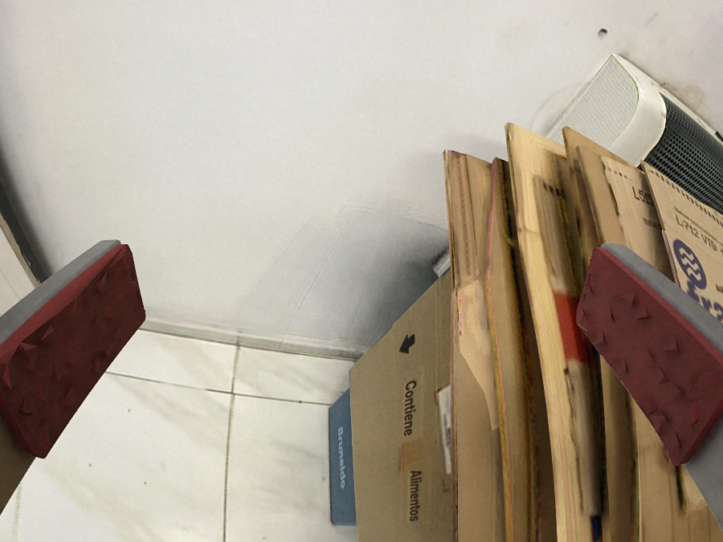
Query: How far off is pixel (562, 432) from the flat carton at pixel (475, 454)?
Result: Around 61 mm.
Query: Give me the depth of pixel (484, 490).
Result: Around 242 mm.
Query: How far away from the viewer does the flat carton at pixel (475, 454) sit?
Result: Around 252 mm.
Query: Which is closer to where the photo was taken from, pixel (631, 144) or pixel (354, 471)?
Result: Pixel (631, 144).
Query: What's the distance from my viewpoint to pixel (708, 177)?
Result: Around 402 mm.
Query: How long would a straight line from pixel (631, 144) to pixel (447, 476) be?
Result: Around 415 mm.
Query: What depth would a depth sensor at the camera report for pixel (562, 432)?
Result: Around 225 mm.
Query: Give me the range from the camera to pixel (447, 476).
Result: Around 399 mm.
